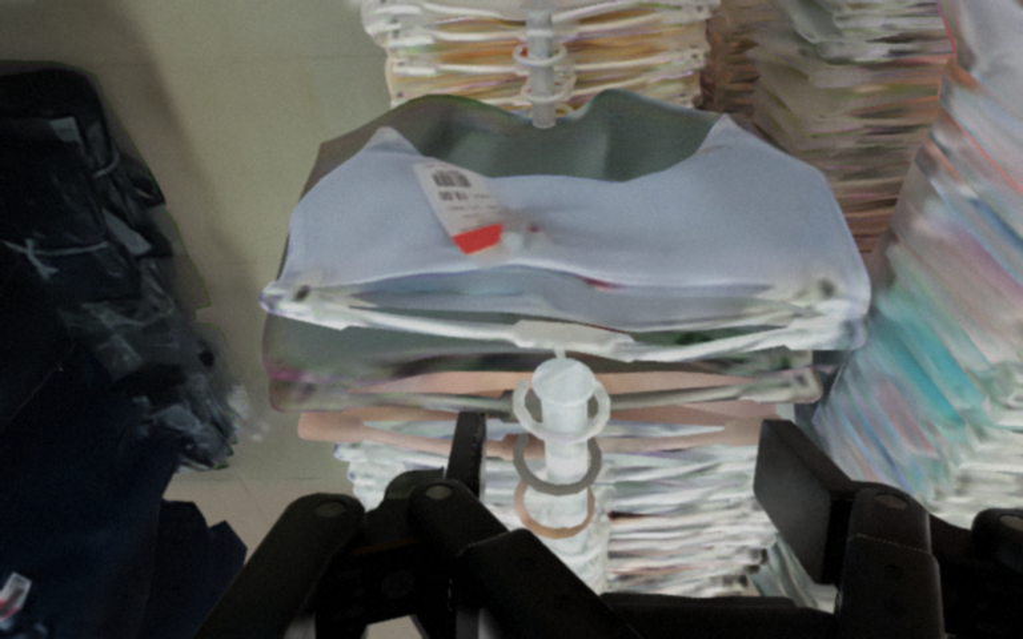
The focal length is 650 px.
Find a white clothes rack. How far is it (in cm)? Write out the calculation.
Pixel: (564, 384)
Edge pixels: (563, 358), (563, 432)
Size in the image = 432 − 358 = 74 px
Actual size ≈ 3.1 cm
Depth = focal length × actual size / size in the image = 650 × 3.1 / 74 = 27.2 cm
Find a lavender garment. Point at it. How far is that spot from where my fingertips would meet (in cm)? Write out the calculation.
Where the fingertips would meet: pixel (617, 438), depth ≈ 17.2 cm
Lavender garment: pixel (594, 257), depth ≈ 34.1 cm
Ahead = object depth − fingertip depth = 34.1 − 17.2 = 16.9 cm
Right of the fingertips ≈ 1.6 cm
Down from the fingertips ≈ -6.4 cm
Distance = √(ahead² + right² + down²) = √(16.9² + 1.6² + (-6.4)²) = 18.1 cm
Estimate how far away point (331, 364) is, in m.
0.351
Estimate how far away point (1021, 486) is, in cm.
41.2
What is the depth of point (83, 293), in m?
1.697
